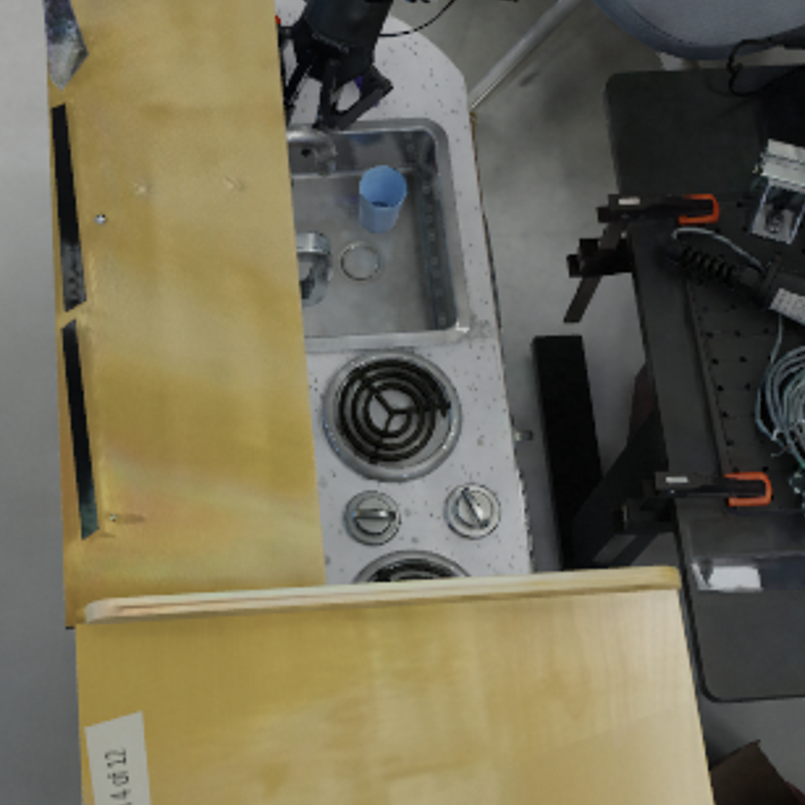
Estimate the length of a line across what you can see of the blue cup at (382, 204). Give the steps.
Real size ≈ 7.0 cm
Opposite edges: (382, 165), (382, 232)
Size in pixels = 232 - 165 = 67 px
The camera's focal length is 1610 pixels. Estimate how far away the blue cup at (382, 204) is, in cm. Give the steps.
Depth = focal length * real size / size in pixels = 1610 * 7.0 / 67 = 168.2 cm
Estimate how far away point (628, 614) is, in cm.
103.5
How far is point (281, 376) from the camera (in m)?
1.107
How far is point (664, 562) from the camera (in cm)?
208.4
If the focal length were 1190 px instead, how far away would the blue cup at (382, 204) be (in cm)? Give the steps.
Depth = focal length * real size / size in pixels = 1190 * 7.0 / 67 = 124.3 cm
